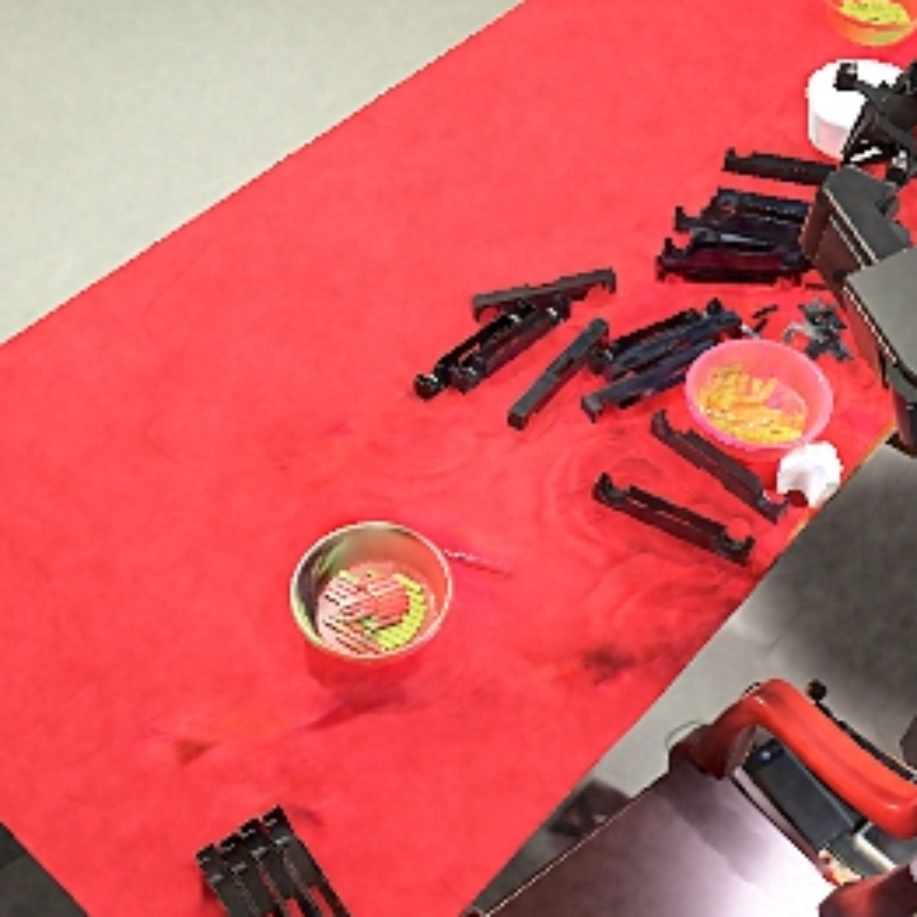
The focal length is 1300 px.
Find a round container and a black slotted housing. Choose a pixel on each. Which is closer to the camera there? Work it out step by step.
Round container: pixel (414, 565), depth ≈ 144.5 cm
Black slotted housing: pixel (299, 862), depth ≈ 124.8 cm
Compare the depths: 124.8 < 144.5
Closer: black slotted housing
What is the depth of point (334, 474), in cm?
153.0
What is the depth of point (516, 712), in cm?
134.7
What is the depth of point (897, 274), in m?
1.201
